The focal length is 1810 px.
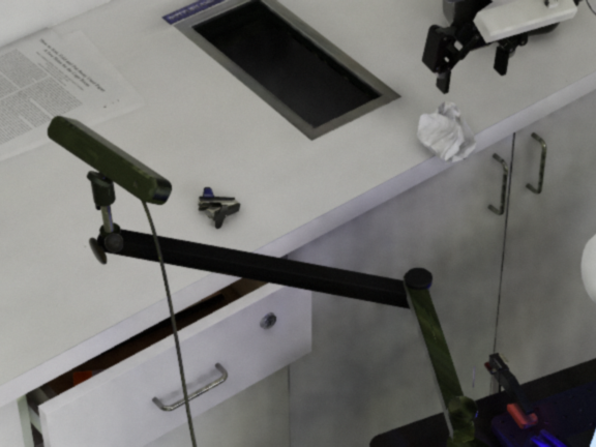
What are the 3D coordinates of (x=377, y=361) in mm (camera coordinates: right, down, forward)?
(123, 214, 2799)

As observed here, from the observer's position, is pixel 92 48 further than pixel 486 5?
Yes

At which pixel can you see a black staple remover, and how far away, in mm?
(227, 205), 2427 mm

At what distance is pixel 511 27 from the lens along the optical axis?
224.9cm

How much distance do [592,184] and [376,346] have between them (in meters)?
0.458

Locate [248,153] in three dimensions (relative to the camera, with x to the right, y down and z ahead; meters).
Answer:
(-0.069, -0.099, 2.560)

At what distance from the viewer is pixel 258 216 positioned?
2462mm

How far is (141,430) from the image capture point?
241.2cm

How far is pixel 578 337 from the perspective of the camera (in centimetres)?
317.2

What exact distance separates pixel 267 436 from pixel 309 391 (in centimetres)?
9.2

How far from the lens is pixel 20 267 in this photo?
239.2 cm

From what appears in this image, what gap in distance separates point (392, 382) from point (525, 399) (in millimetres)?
613

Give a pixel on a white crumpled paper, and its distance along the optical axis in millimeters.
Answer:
(447, 128), 2537 millimeters

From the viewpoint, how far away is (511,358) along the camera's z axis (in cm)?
306.1

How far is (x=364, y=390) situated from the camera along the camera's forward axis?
2.822 metres

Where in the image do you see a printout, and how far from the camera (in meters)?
[95,57], 2.727 meters

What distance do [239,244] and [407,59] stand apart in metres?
0.473

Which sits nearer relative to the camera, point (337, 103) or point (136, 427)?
point (136, 427)

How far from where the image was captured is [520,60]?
8.908 ft

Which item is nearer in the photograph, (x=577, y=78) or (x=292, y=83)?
(x=577, y=78)
